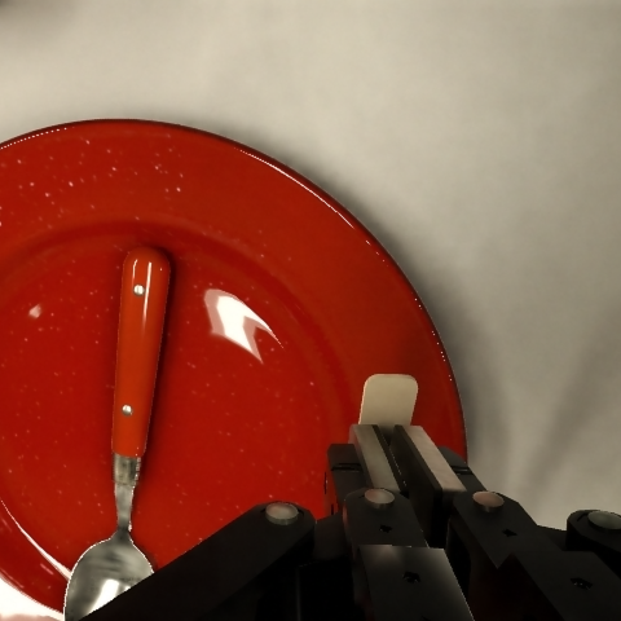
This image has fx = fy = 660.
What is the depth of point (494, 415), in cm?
25.0
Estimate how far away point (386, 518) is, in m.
0.11
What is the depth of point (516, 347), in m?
0.24
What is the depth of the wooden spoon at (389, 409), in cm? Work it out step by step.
Real size ≈ 1.3 cm
Edge pixels: (361, 405), (412, 413)
Size in pixels = √((412 - 361)² + (413 - 405)²) = 52 px
Depth = focal length · real size / size in pixels = 660 · 1.3 / 52 = 16.5 cm
